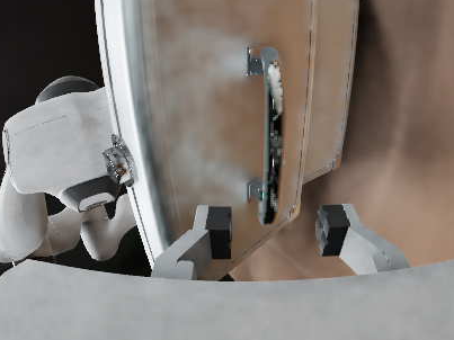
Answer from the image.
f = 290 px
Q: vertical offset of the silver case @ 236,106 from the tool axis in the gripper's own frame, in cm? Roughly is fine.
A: up by 3 centimeters
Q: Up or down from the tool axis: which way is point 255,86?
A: up
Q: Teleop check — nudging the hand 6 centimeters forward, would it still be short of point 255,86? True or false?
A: true
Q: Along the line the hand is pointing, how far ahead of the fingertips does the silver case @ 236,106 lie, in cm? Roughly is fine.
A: 6 centimeters
